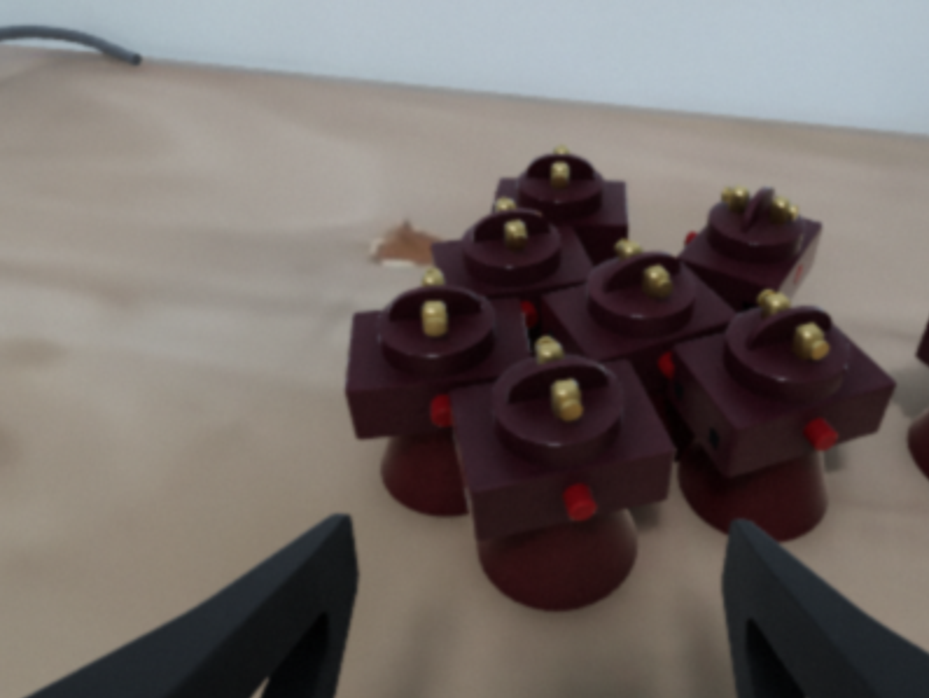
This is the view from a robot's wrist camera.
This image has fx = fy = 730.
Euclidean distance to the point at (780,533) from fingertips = 4.1 inches
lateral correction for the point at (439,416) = Left 1.1 inches
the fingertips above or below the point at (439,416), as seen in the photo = Below
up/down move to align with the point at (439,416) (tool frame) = Down 0.6 inches
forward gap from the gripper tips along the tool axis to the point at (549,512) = 1.6 inches
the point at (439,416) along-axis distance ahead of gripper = 2.5 inches
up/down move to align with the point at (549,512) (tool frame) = Down 1.1 inches
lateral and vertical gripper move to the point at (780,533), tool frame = Right 2.5 inches / down 2.1 inches
